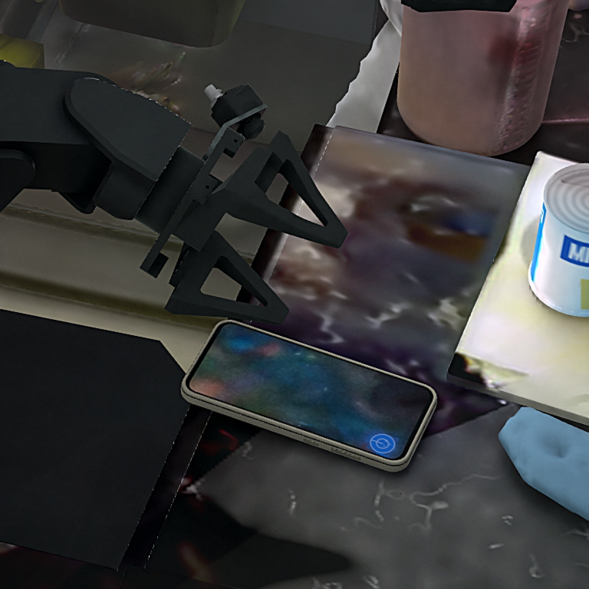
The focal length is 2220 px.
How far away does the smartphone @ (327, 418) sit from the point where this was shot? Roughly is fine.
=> 149 centimetres.
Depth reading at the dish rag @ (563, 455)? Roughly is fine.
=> 147 centimetres.
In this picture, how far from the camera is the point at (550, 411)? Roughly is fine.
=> 152 centimetres.
